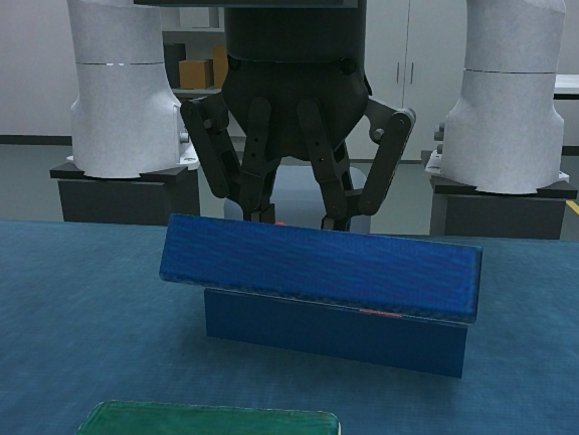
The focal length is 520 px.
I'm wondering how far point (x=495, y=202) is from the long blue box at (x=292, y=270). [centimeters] Estimated: 44.4 cm.
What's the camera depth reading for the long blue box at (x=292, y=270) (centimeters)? Estimated at 25.6 cm.
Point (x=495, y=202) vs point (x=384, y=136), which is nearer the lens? Point (x=384, y=136) is nearer the lens.
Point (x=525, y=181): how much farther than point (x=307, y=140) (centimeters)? It's 33.4 cm farther away.
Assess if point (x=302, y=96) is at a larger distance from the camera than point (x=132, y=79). nope
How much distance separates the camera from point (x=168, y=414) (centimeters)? Somewhere near 22.7 cm.
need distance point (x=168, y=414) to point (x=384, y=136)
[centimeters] That's roughly 16.7 cm.
